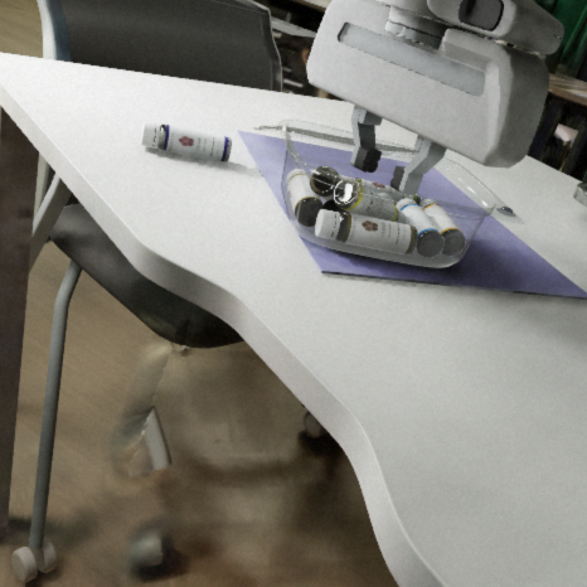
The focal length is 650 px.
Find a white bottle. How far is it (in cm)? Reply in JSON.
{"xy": [185, 141], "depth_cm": 58.1}
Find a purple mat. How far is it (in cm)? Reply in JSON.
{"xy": [518, 270], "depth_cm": 57.5}
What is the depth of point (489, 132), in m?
0.419
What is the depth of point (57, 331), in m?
0.950
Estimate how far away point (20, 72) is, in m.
0.681
